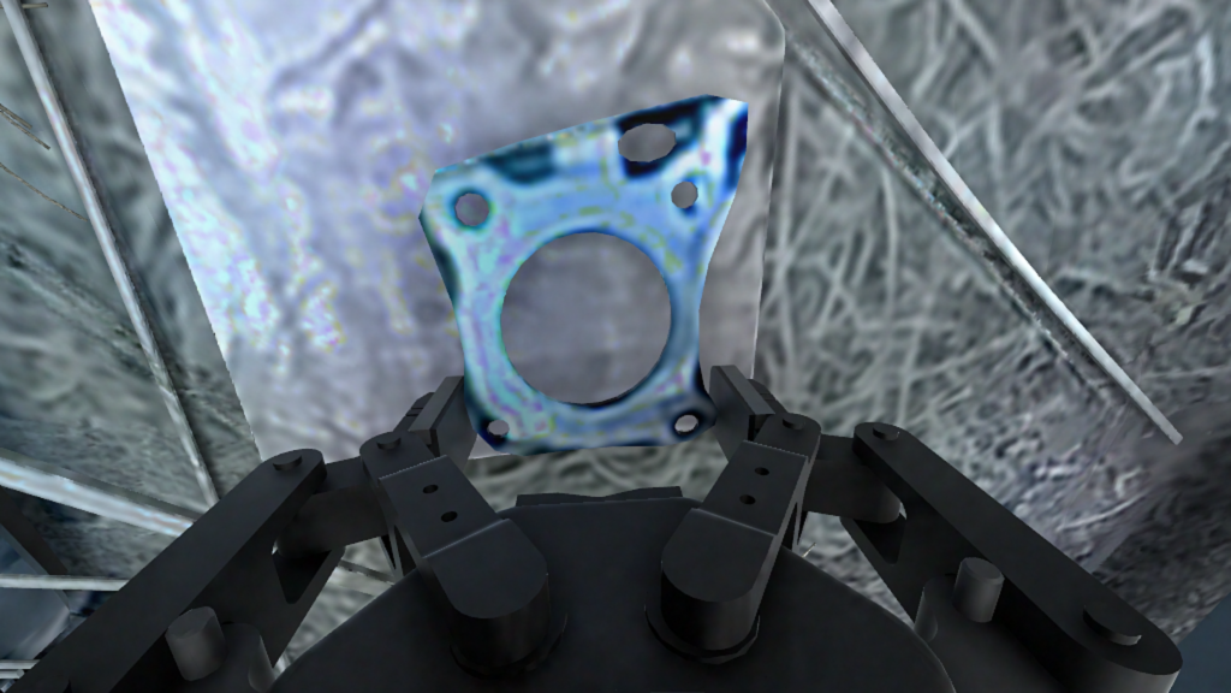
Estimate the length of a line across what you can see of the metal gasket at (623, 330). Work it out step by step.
Real size ≈ 9.3 cm
Edges: (575, 126), (651, 446)
Apparent size = √((651 - 575)² + (446 - 126)²) = 329 px
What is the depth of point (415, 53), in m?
0.133
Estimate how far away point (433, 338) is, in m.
0.163
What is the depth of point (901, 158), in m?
0.176
